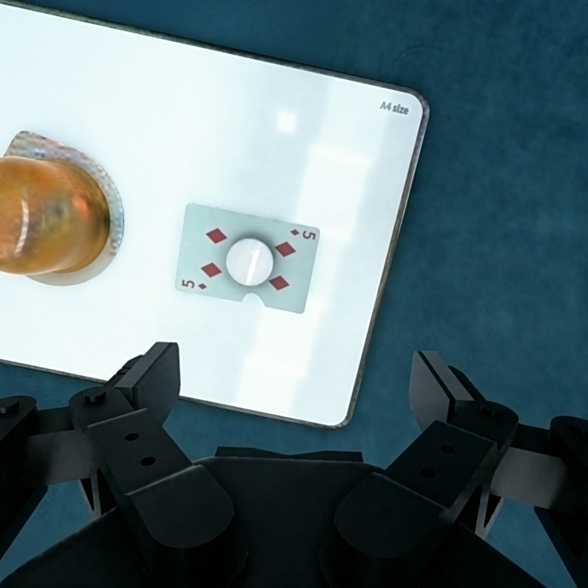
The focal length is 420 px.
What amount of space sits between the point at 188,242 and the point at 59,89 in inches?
4.62

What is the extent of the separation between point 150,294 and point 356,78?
18.3cm

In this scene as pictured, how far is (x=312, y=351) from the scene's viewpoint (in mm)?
275

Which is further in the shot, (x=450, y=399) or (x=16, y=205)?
(x=16, y=205)

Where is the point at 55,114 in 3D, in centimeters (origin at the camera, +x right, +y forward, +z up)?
(-14.5, 25.2, 10.9)

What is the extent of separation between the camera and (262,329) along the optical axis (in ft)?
0.90

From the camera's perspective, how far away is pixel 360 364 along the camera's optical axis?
275 millimetres

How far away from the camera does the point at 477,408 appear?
10.4 centimetres

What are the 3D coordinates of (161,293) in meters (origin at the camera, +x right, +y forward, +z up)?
(-0.087, 0.271, 0.000)

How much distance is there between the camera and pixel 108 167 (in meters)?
0.26

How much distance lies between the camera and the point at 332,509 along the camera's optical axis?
0.07m

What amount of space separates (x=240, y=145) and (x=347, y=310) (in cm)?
12.2

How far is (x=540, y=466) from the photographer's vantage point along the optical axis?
96mm

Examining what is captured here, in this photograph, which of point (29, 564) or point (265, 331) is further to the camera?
point (265, 331)

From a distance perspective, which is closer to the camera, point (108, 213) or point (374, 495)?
point (374, 495)

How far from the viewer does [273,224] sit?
25.8cm

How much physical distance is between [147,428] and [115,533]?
0.02 meters
